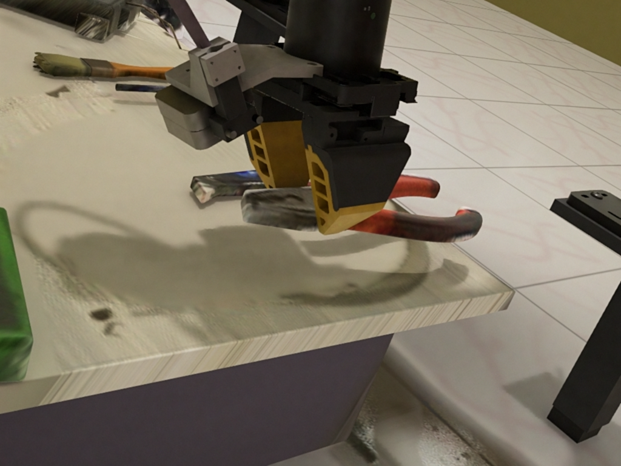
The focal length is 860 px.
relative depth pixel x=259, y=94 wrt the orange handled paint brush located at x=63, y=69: -7 in
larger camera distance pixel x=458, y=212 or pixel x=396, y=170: pixel x=458, y=212
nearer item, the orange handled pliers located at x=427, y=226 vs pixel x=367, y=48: pixel x=367, y=48
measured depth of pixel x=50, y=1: 32 in
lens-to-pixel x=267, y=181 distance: 21 in
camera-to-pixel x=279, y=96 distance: 19 in
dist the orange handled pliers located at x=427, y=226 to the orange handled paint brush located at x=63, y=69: 13 in
